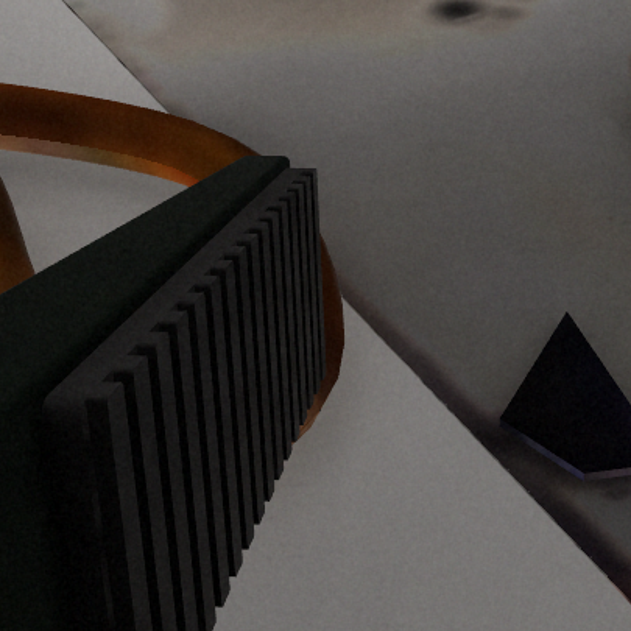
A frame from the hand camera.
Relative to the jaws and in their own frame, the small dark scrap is 0.9cm right, 2.4cm down and 3.3cm forward.
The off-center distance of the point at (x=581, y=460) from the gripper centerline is 1.0cm right.
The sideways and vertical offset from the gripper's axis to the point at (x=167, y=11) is 7.2cm left and 1.9cm up.
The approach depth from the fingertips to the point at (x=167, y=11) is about 14.3cm.
